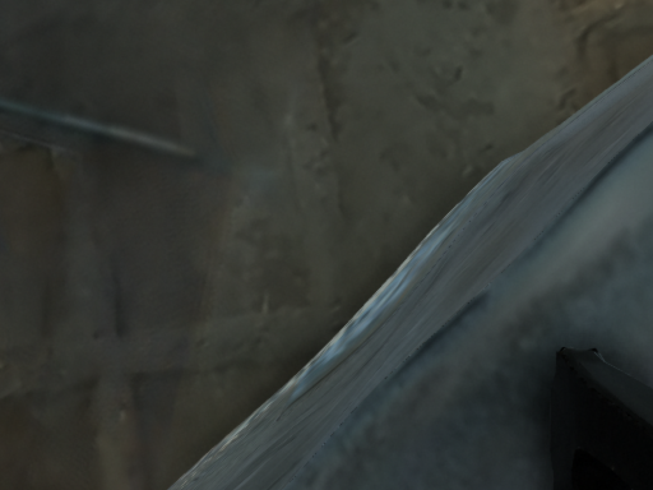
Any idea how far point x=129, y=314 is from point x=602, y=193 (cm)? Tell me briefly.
Straight line: 28.2 cm.
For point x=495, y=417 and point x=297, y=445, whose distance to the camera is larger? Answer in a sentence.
Point x=297, y=445 is deeper.
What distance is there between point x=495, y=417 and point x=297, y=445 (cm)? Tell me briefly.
Best guess: 5.3 cm.
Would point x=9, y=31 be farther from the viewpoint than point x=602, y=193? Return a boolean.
true
